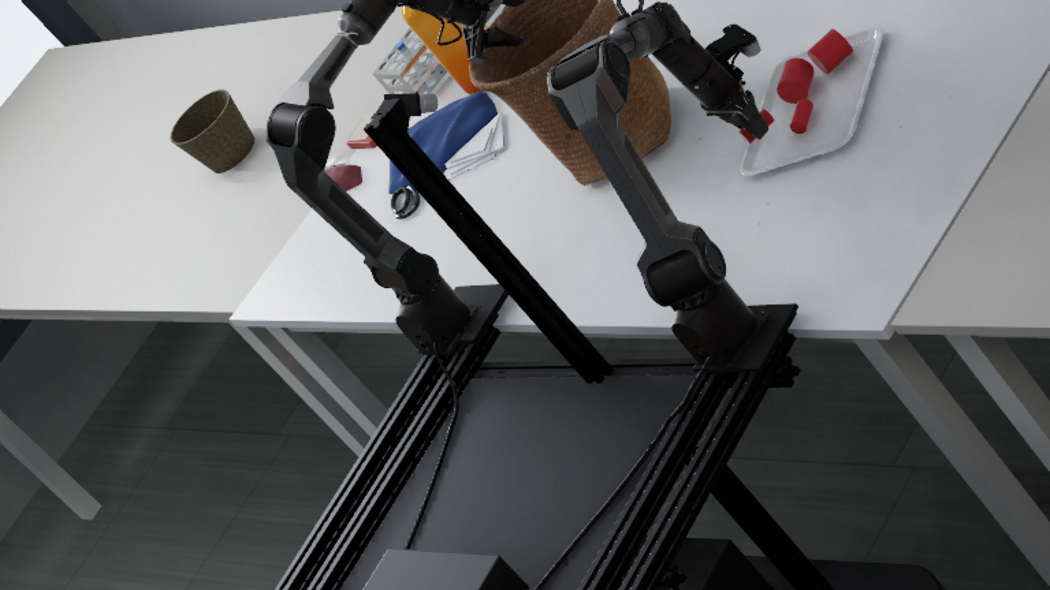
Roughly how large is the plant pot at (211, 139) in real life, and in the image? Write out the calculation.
Actual size: about 12.2 cm
Edge pixels: (192, 157), (239, 109)
Size in the image = sqrt((239 - 192)^2 + (157 - 109)^2) = 67 px
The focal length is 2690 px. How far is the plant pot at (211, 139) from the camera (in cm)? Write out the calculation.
Depth = focal length * actual size / size in the image = 2690 * 12.2 / 67 = 489.8 cm
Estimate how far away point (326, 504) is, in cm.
543.3
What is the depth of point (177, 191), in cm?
502.7
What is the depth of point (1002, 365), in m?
3.422
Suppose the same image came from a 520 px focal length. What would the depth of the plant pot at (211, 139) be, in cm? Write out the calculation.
Depth = focal length * actual size / size in the image = 520 * 12.2 / 67 = 94.7 cm
